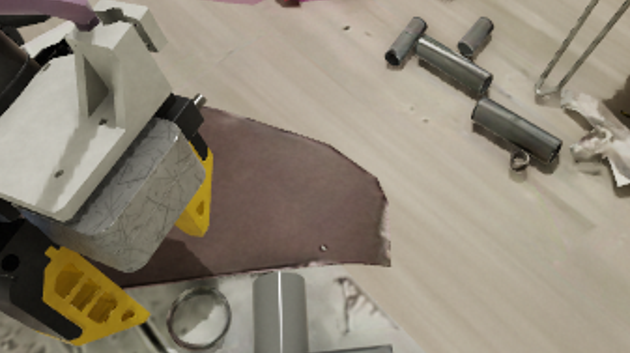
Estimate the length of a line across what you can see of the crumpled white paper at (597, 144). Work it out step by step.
Physical span: about 5.9 cm
Opposite edges: (580, 162), (620, 122)
Span in the image = sqrt((620 - 580)^2 + (162 - 122)^2) = 57 px
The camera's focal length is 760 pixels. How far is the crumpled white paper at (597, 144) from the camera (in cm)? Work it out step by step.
Distance = focal length * physical span / span in the image = 760 * 5.9 / 57 = 78.7 cm
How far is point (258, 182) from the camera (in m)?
0.397
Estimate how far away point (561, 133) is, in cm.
78.5
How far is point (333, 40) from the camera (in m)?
0.870
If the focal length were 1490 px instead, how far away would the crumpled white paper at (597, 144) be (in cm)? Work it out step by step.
Distance = focal length * physical span / span in the image = 1490 * 5.9 / 57 = 154.2 cm
